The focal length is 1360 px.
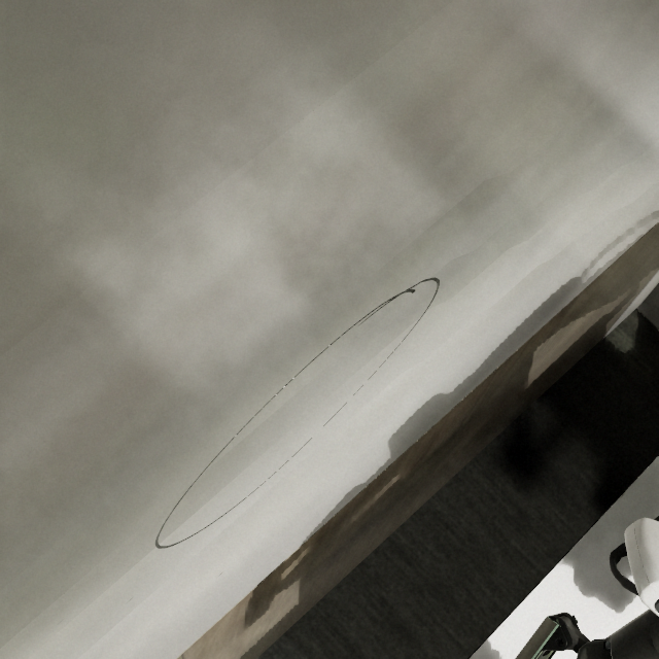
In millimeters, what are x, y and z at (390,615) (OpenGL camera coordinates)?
(98, -457, -2182)

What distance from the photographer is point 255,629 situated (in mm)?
1694

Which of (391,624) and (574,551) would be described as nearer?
(574,551)

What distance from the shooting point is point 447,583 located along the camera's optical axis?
7.237ft

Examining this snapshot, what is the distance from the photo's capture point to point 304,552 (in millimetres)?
1392

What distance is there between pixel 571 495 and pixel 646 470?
1.096 meters

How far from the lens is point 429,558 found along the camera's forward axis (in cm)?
221.7

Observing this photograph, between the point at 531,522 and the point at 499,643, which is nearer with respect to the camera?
the point at 499,643

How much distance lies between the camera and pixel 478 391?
1440mm

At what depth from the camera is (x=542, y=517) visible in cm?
225.5

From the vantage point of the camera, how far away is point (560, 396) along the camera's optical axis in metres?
2.327

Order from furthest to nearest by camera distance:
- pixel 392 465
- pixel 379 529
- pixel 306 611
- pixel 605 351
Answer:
pixel 605 351, pixel 306 611, pixel 379 529, pixel 392 465

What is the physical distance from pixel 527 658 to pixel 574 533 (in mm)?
1367

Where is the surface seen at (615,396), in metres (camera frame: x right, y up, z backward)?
(0.489, -0.116, -2.335)

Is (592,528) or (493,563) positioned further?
(493,563)

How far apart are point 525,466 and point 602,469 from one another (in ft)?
0.431

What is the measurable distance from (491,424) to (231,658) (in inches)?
20.18

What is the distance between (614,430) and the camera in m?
2.315

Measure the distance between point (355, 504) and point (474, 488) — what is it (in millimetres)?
893

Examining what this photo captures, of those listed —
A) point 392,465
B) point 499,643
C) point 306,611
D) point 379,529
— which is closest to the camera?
point 499,643

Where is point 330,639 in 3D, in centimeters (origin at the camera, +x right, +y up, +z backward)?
(0.1, -49.2, -216.1)

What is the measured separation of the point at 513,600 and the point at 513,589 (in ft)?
0.060

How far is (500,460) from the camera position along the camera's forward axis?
2.281m
